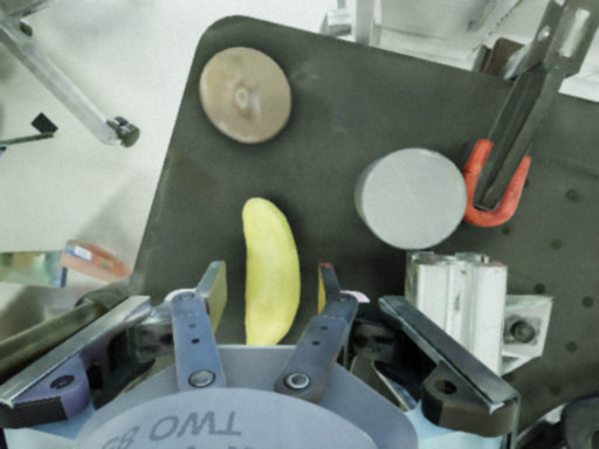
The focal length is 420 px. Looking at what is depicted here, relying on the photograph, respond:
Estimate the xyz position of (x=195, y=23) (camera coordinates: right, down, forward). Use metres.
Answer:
(-0.236, -0.458, 0.949)

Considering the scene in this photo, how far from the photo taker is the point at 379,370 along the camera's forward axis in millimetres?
156

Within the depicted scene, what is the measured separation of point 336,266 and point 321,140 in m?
0.074

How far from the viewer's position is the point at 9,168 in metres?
1.035

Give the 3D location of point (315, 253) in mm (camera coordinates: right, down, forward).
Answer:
(9, 17, 247)

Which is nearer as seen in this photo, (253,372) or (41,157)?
(253,372)

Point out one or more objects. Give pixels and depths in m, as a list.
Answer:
- brown round disc [250, 82]: 0.234 m
- gray cylinder [435, 192]: 0.173 m
- black clamp [557, 41]: 0.176 m
- yellow banana [262, 292]: 0.222 m

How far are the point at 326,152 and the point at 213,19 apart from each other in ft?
2.782

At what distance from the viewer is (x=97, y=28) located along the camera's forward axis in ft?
3.204

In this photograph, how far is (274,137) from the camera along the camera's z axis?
24.2 centimetres

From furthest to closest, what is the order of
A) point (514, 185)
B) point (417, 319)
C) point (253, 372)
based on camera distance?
point (514, 185), point (417, 319), point (253, 372)

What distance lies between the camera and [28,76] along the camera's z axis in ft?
3.304

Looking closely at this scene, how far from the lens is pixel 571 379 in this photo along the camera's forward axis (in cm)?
22.6

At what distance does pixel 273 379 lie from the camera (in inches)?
4.58

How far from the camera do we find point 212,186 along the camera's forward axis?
0.249 m

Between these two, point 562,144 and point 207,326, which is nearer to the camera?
point 207,326

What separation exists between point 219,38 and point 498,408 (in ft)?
0.744

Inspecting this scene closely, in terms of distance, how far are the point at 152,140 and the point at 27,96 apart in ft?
1.099
